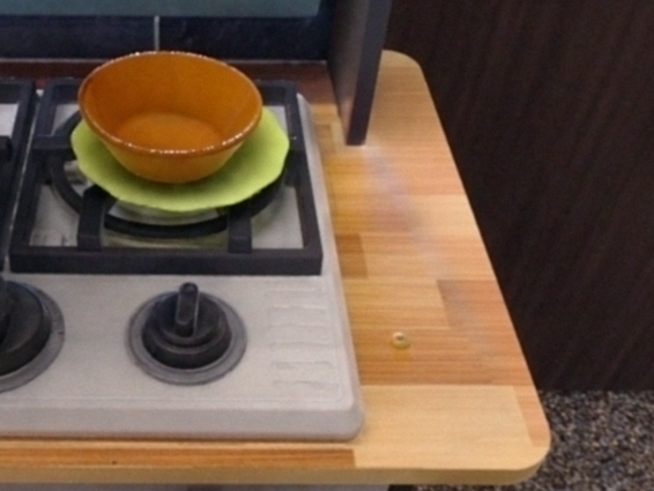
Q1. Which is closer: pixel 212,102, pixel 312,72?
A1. pixel 212,102

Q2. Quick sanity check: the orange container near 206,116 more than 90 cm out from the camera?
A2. no

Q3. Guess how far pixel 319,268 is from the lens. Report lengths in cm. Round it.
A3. 37

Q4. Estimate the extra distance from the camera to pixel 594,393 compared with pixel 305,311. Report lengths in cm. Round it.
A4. 70

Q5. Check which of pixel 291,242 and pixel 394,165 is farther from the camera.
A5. pixel 394,165

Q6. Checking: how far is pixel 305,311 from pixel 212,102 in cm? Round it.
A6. 11

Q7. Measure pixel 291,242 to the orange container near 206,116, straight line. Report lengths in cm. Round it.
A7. 7

